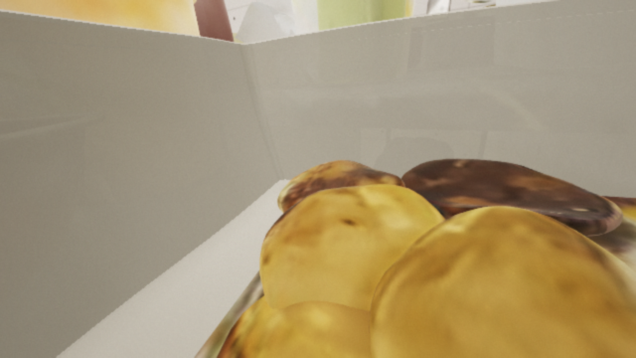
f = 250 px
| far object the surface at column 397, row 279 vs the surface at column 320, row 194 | The surface at column 320, row 194. |
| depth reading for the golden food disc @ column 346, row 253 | 8.4cm. |
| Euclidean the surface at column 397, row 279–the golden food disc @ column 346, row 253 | 1.8cm. |
